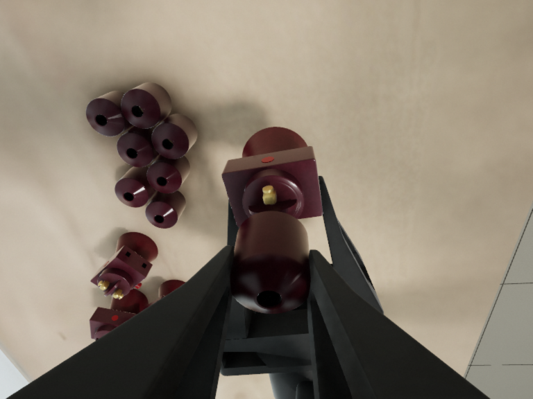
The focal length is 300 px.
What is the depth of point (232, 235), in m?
0.17
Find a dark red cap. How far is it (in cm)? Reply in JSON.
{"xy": [285, 262], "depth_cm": 9.9}
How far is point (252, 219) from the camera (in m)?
0.12
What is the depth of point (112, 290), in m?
0.27
